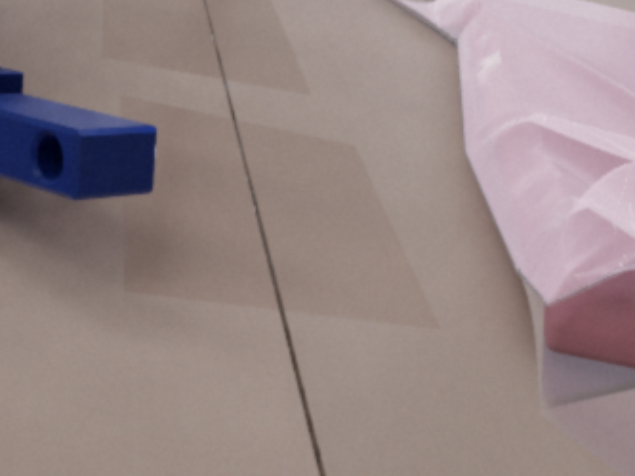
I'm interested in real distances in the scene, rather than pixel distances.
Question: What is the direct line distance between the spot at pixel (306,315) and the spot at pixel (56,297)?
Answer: 46 mm.

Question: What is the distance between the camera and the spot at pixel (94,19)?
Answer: 440 mm.

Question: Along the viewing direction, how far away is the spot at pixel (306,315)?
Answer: 274 mm.

